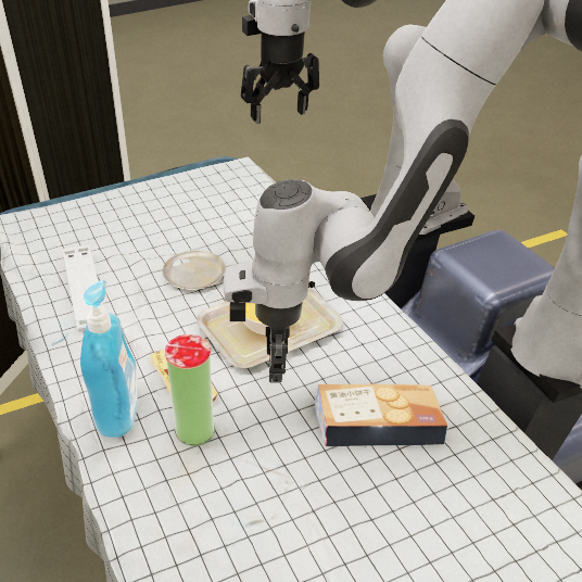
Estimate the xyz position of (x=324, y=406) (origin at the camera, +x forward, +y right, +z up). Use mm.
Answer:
(1061, 53, -196)

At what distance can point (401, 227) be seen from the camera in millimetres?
850

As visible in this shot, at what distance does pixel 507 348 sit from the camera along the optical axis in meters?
1.247

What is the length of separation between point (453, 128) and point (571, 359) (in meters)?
0.546

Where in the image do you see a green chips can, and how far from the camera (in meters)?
(188, 397), 0.957 meters

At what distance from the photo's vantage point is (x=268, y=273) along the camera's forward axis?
93.8 centimetres

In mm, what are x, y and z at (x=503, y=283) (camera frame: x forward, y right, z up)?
(1370, 424, 7)

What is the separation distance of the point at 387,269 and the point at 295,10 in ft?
1.653

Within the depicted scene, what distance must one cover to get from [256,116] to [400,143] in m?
0.346

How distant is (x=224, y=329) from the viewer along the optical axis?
49.35 inches

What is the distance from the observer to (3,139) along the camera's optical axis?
5.173 feet

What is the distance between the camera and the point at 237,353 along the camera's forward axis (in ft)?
3.957

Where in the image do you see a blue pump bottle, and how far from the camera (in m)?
(114, 417), 0.992 m

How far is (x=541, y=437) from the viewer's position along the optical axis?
4.233 feet

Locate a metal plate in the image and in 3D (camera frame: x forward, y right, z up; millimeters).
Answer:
[206, 276], at (1380, -186, 28)

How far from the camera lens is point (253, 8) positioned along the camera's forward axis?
1.176m

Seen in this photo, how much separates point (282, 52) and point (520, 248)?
678mm
